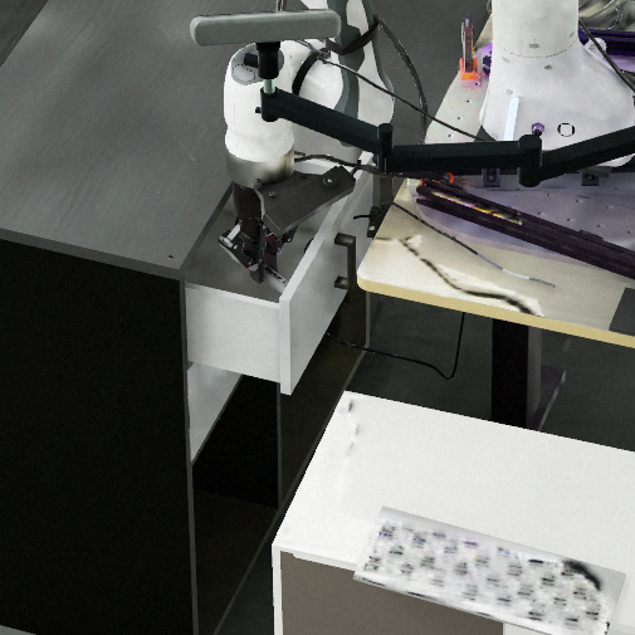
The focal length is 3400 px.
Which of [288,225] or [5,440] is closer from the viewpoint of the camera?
[288,225]

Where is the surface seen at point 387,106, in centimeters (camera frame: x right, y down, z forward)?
(8.9, -26.7, 429.3)

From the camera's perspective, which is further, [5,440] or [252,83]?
[5,440]

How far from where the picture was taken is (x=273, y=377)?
4.43 meters

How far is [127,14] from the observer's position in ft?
15.57

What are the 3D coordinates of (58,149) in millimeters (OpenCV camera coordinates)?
(-344, -224, 4517)

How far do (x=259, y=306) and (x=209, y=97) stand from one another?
38.3cm

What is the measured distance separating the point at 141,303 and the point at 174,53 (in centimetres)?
44.7

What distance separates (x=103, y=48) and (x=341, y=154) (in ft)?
1.47

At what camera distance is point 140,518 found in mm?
4657

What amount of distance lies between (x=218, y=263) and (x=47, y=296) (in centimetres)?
27.1

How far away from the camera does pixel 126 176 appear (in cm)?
447.3

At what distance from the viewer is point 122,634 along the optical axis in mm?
4826

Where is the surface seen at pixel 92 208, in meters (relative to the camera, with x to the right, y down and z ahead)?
(-0.293, -0.142, 4.424)

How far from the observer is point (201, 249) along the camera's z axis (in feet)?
15.15

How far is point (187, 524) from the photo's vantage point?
182.35 inches

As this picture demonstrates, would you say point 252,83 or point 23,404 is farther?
point 23,404

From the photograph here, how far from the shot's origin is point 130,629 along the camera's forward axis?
481.3 centimetres

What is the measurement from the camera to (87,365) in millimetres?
4501

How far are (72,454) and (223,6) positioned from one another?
2.186ft

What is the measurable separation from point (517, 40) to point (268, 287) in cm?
48.2
